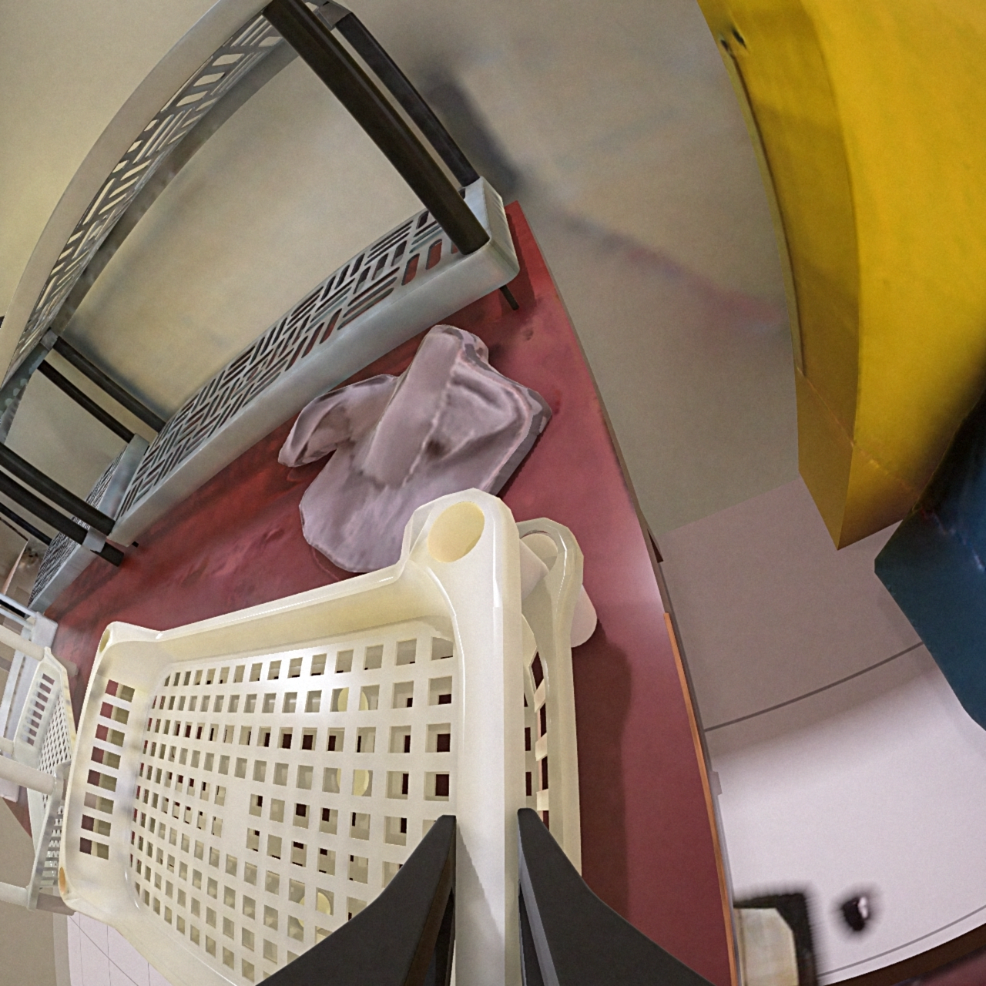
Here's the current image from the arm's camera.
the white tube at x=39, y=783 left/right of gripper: left
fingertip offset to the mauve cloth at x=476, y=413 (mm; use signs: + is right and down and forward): [-7, -86, 175]
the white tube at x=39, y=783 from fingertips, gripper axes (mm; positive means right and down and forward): [-367, 184, 116]
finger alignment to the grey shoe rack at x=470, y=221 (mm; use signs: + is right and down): [-12, -205]
